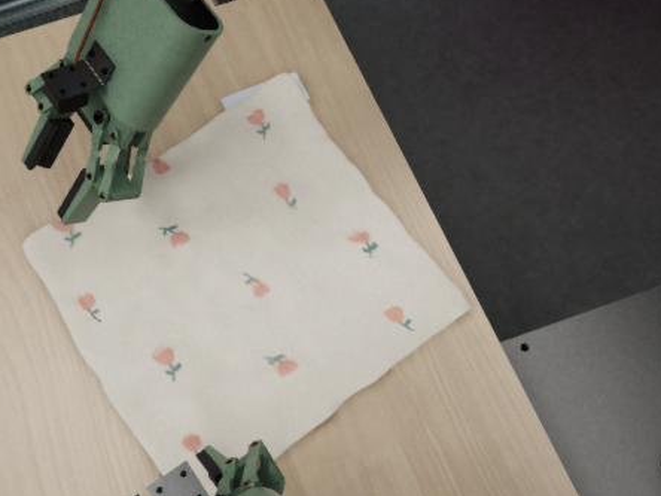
est. distance the surface at (189,18) to the surface at (238,443) (inches) ... 12
the surface at (283,127) z-depth (inches) ... 33
the surface at (457,455) observed depth (inches) ... 28
the surface at (588,396) z distance from camera (inches) ... 42
